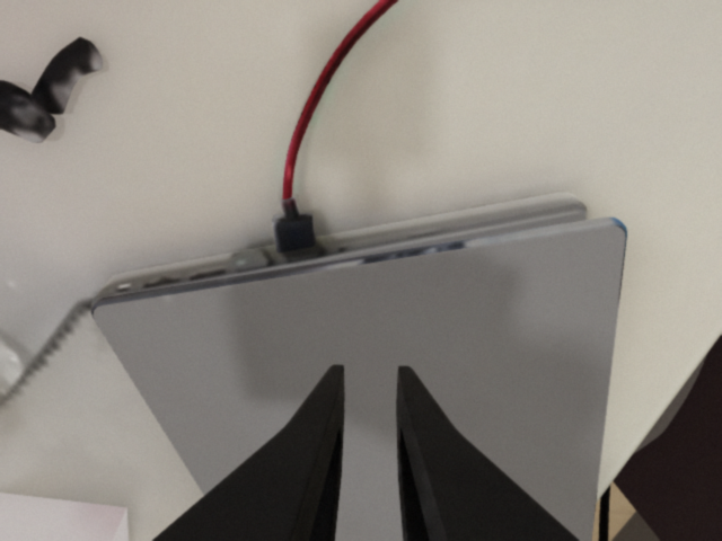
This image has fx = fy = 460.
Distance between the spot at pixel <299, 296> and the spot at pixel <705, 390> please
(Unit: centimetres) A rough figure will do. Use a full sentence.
The vector from the spot at pixel <299, 296> to the spot at pixel <705, 390> has a length of 71 centimetres.
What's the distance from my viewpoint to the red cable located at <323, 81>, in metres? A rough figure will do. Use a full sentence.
Measured from the camera, the red cable located at <323, 81> is 0.16 metres away.
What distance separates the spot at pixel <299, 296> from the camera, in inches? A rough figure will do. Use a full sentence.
The distance between the lens and the spot at pixel <299, 296> is 7 inches.
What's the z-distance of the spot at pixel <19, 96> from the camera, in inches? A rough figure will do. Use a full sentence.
The spot at pixel <19, 96> appears at a camera distance of 6 inches.
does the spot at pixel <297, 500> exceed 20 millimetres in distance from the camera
yes
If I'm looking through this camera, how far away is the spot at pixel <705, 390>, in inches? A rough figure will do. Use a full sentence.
The camera sees the spot at pixel <705, 390> at a depth of 25 inches.
